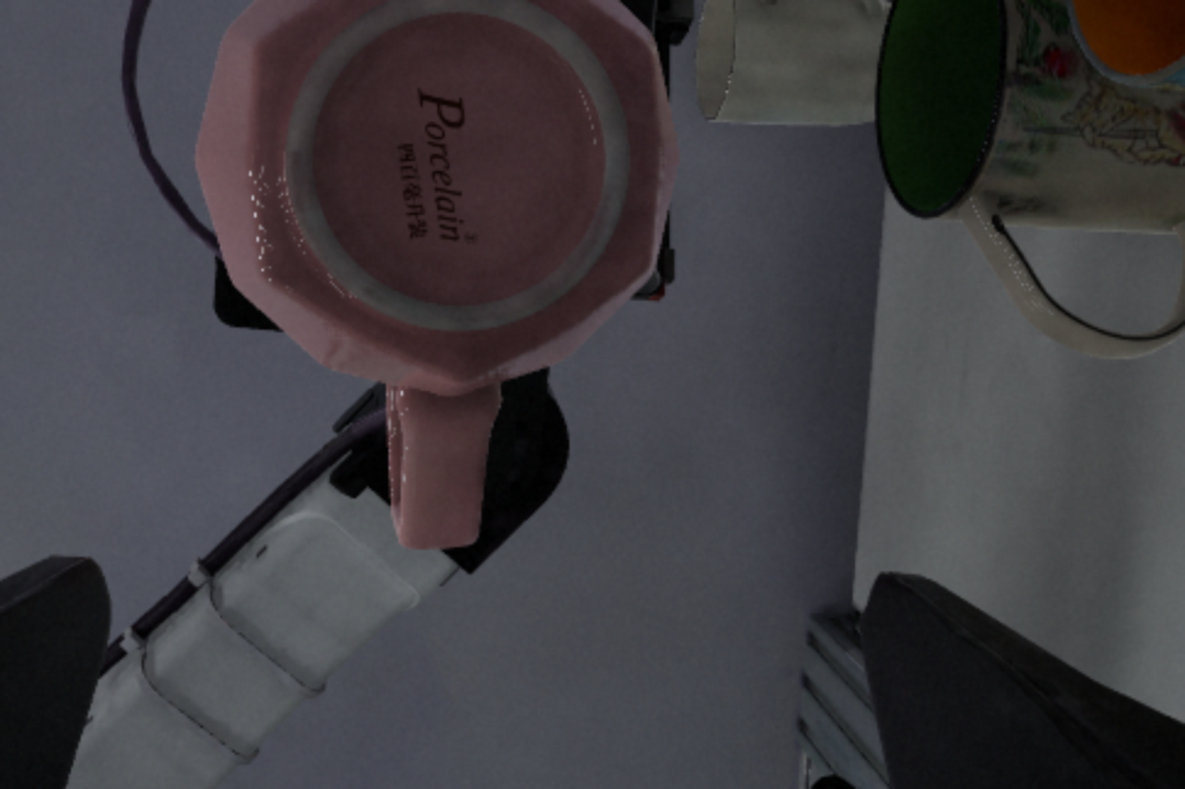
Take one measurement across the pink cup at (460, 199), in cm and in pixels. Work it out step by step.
Actual span: about 6.8 cm
Edges: (273, 320), (661, 70)
Apparent span = sqrt((661 - 273)^2 + (320 - 70)^2) = 462 px
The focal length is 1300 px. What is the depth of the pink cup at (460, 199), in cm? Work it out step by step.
Depth = focal length * actual span / apparent span = 1300 * 6.8 / 462 = 19.1 cm
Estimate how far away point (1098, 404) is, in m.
0.545
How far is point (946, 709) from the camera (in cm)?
12.5
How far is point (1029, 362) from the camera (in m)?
0.601
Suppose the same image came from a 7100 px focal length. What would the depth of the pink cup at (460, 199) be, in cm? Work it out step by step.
Depth = focal length * actual span / apparent span = 7100 * 6.8 / 462 = 104.5 cm
